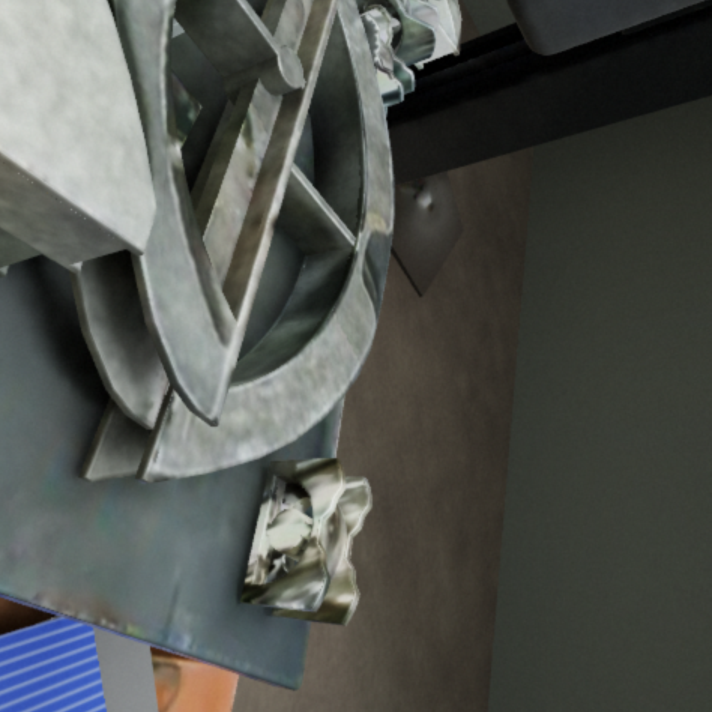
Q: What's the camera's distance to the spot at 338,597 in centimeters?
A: approx. 29.2 cm
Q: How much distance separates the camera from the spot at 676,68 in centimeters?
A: approx. 78.3 cm
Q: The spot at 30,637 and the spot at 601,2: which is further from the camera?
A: the spot at 601,2
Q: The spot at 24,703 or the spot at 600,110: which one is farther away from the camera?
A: the spot at 600,110
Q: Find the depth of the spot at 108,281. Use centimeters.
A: approx. 21.1 cm
